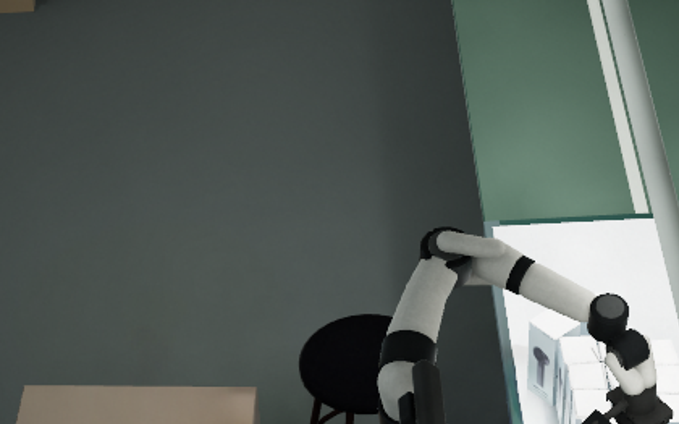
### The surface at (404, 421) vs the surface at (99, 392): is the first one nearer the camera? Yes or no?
Yes

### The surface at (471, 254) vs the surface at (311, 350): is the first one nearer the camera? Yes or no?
Yes

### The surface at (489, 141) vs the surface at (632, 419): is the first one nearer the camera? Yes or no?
No

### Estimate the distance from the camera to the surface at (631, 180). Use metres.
4.88 m

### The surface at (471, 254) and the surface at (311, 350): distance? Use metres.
1.34 m

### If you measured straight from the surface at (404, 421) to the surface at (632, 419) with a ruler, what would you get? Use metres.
0.45 m

